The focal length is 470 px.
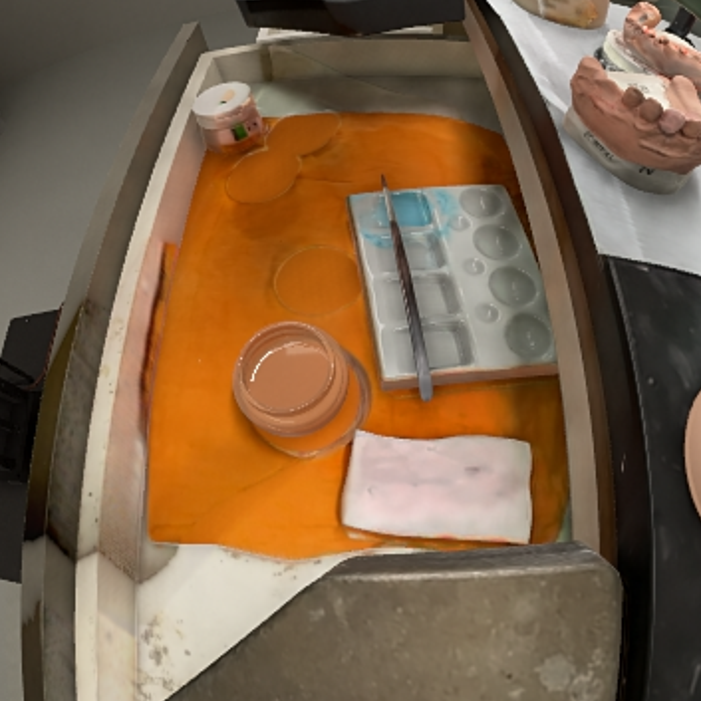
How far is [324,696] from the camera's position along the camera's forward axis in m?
0.12

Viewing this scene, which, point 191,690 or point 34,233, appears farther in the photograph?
point 34,233

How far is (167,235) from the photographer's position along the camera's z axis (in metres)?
0.36

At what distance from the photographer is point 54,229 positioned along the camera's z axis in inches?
56.67

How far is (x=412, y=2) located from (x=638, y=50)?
201mm

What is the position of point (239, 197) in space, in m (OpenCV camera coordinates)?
(-0.097, -0.142, 0.402)

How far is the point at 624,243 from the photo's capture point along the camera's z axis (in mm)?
150

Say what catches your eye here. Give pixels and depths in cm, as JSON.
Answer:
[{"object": "white sponge", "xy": [406, 499], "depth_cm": 27.3}, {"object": "pink dental model", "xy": [654, 136], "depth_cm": 13.7}]

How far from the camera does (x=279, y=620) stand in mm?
133

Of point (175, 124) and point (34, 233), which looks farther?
point (34, 233)

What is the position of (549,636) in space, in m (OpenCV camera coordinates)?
(0.061, 0.081, 0.110)

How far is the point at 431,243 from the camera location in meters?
0.35

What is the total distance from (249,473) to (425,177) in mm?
291

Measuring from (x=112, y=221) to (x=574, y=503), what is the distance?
0.35 meters

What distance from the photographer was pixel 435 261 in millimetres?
343

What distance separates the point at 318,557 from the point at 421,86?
484 mm

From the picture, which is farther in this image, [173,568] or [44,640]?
[173,568]

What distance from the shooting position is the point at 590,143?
0.17 metres
